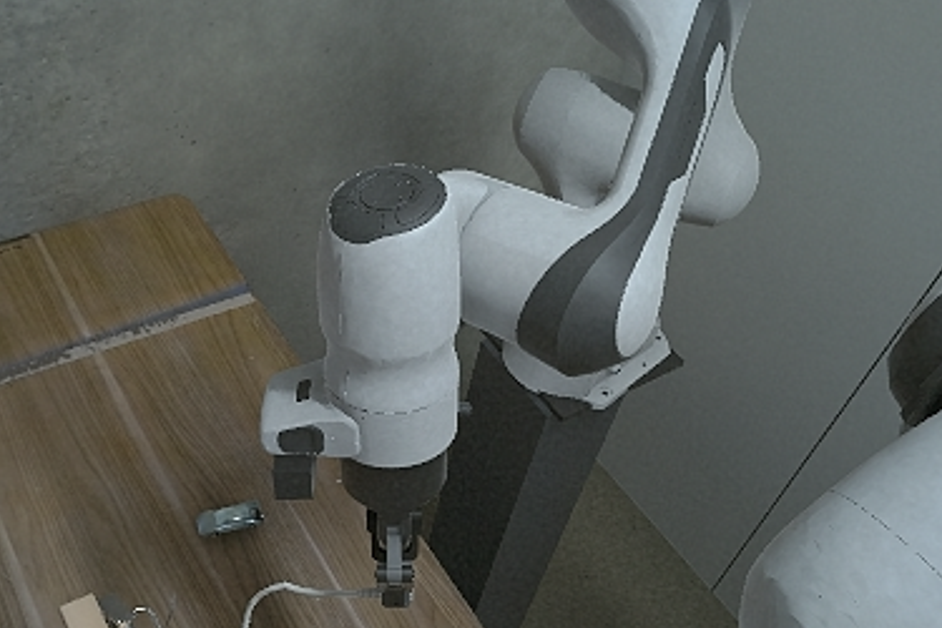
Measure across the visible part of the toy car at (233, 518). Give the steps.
Real size ≈ 6.7 cm
Opposite edges: (198, 526), (260, 513)
Size in the image = √((260 − 198)² + (526 − 513)²) = 63 px
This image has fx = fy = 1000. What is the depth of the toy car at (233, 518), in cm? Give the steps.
Distance = focal length × real size ÷ size in the image = 1000 × 6.7 ÷ 63 = 106.3 cm
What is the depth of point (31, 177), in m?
1.291
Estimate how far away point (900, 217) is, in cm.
141.2
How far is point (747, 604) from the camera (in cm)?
44.4
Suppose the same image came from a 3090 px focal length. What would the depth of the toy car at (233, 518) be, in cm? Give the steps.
Distance = focal length × real size ÷ size in the image = 3090 × 6.7 ÷ 63 = 328.6 cm
